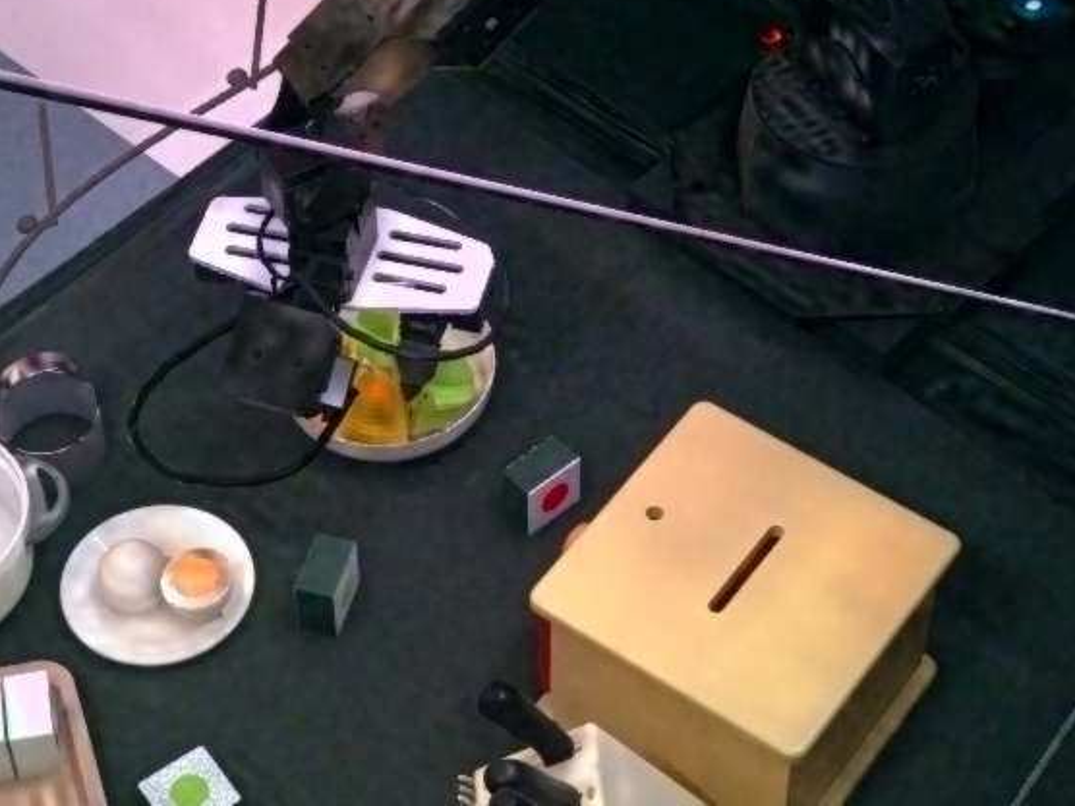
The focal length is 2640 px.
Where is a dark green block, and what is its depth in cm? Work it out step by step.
Location: (335, 561)
Edge pixels: (308, 629), (344, 539)
Span in the image = √((344 - 308)² + (629 - 539)²) = 97 px
Real span ≈ 5.0 cm
Distance = focal length × real span / span in the image = 2640 × 5.0 / 97 = 136.1 cm
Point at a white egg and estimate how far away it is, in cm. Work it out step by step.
Location: (122, 580)
Edge pixels: (132, 539), (132, 616)
Span in the image = 616 - 539 = 77 px
Real span ≈ 3.9 cm
Distance = focal length × real span / span in the image = 2640 × 3.9 / 77 = 133.7 cm
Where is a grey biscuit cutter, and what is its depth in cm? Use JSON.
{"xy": [47, 391], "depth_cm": 143.9}
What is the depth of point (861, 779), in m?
1.277
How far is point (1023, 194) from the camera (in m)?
1.493
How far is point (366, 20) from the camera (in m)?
1.202
